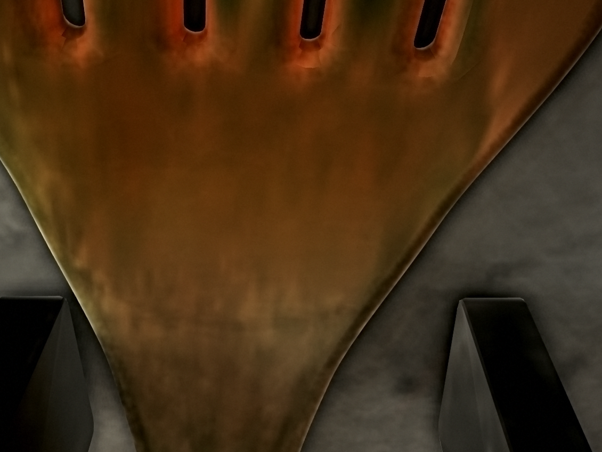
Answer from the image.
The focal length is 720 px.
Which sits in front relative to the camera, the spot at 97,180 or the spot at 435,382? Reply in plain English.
The closer one is the spot at 97,180.
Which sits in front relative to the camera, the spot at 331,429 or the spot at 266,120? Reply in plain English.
The closer one is the spot at 266,120.
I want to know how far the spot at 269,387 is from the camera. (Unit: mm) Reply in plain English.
Estimated at 77 mm.
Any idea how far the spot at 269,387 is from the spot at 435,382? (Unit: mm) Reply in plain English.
About 23 mm, straight-line.
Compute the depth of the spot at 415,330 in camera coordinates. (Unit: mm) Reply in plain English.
Estimated at 84 mm.
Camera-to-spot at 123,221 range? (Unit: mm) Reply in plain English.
64 mm.
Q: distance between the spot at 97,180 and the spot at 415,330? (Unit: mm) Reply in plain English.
roughly 41 mm
